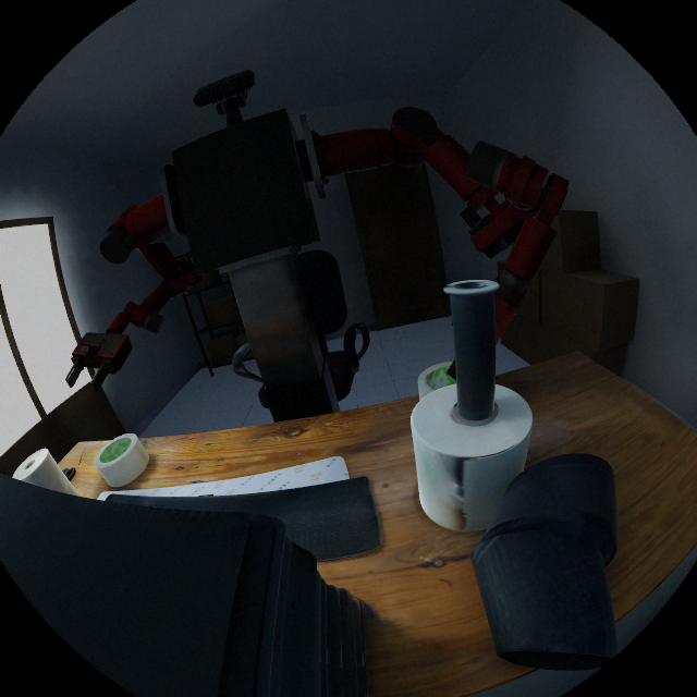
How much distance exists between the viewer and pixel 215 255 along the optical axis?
54.5 centimetres

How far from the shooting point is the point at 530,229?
25.6 centimetres

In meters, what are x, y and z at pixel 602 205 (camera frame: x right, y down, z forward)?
(1.603, -0.903, 1.083)

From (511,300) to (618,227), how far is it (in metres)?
1.771

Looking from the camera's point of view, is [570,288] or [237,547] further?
[570,288]

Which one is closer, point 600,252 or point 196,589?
point 196,589

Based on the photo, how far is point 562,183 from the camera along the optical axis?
20.5 centimetres

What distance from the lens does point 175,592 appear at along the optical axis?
0.060 m

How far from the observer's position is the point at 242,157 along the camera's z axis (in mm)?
470

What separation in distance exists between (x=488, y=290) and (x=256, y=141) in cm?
57.5

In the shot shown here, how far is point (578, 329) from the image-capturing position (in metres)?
1.245

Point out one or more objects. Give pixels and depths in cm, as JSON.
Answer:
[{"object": "white printed sheet", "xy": [281, 479], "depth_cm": 32.5}, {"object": "black bent cylinder", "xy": [535, 572], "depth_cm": 9.3}, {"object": "white roll", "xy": [477, 464], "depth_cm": 17.1}]

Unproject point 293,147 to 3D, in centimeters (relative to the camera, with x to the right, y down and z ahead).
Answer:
(-11.4, -41.6, 47.0)

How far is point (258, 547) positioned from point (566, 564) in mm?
155

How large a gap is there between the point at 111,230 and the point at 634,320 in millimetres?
2397

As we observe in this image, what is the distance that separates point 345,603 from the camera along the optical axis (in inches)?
4.88

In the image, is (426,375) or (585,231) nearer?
(426,375)

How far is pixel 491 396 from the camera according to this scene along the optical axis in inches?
7.67
